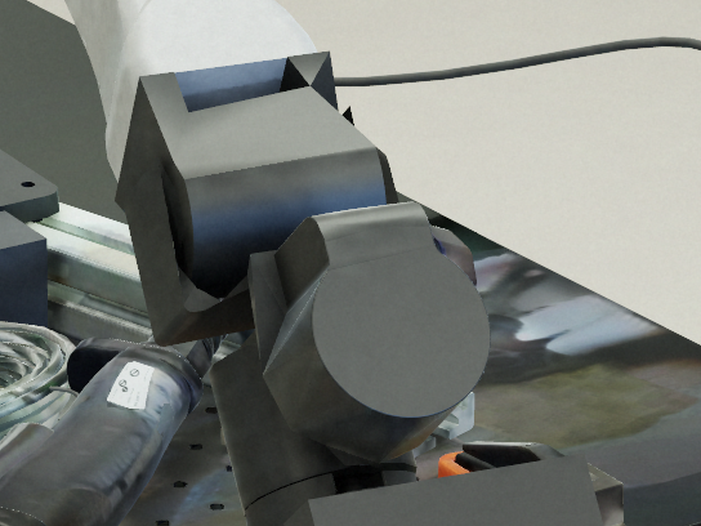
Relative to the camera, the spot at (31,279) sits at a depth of 7.1 ft.
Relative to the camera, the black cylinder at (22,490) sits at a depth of 6.4 ft.
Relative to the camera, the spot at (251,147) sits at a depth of 5.5 ft.
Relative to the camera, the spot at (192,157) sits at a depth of 5.5 ft.
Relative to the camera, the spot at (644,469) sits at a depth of 6.9 ft.
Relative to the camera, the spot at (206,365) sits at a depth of 6.8 ft.
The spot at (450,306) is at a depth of 5.2 ft.
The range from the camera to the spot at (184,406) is 6.7 ft.
